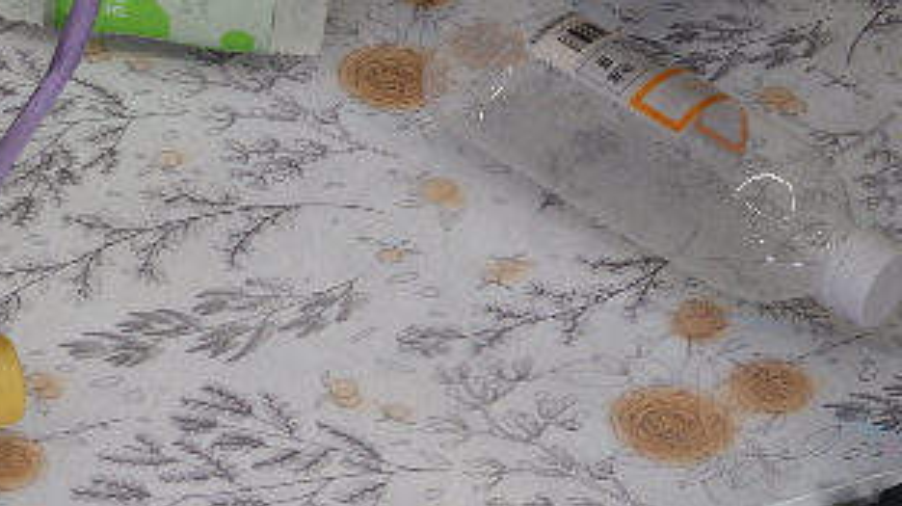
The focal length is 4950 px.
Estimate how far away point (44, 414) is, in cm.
161.4
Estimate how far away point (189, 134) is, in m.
1.730
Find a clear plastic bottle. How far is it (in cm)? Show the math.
Pixel: (536, 82)
Opposite edges: (442, 24), (830, 257)
Apparent span = √((830 - 442)² + (257 - 24)²) = 453 px
Physical span ≈ 16.0 cm
Depth = focal length · physical span / apparent span = 4950 · 16.0 / 453 = 174.8 cm
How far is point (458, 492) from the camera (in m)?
1.592
